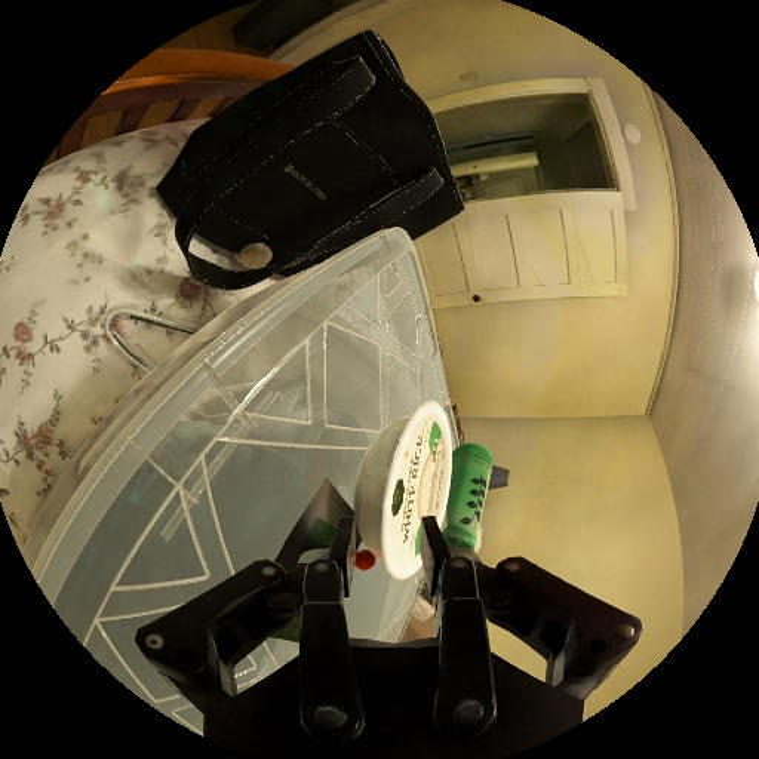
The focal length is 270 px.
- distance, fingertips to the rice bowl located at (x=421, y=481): 77 millimeters
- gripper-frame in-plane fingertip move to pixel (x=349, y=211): Left by 50 millimeters, up by 325 millimeters
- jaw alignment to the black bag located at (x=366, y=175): Left by 21 millimeters, up by 357 millimeters
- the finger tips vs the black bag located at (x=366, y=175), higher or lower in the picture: Lower
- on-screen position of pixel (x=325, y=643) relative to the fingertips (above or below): Below
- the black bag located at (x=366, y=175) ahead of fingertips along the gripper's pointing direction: 194 millimeters
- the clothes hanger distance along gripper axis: 104 millimeters
